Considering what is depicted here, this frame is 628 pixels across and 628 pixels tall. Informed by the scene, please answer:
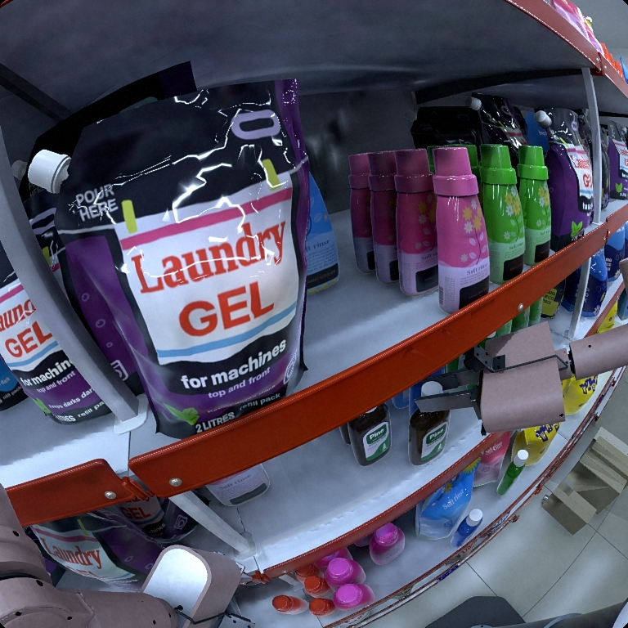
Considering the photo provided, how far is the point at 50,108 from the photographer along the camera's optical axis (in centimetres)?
18.3

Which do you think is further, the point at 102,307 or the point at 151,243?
the point at 102,307

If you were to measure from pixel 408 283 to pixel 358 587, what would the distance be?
1.828 feet

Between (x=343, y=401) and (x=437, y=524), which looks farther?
(x=437, y=524)

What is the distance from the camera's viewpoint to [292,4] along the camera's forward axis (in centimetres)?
18.8

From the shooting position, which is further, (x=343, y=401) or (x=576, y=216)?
(x=576, y=216)

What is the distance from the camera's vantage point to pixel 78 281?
0.206 m

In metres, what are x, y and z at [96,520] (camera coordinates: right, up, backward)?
(-0.240, -0.227, -0.217)

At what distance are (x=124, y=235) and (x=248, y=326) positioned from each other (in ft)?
0.262

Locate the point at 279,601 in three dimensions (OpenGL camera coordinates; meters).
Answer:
(-0.069, -0.574, -0.410)

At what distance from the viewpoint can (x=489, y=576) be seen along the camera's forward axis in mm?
819

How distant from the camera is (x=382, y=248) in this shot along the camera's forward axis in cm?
34.3

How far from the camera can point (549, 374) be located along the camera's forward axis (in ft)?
0.820

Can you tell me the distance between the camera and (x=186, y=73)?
0.205 m

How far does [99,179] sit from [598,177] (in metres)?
0.782

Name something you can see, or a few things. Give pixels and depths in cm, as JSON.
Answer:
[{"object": "pink softener bottle", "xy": [461, 185], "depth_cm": 22.5}, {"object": "red-orange bottle", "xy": [283, 601], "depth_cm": 41.0}, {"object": "black purple pouch", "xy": [219, 325], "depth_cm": 14.3}]

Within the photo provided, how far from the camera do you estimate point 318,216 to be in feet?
1.145

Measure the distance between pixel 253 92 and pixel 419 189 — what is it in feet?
0.635
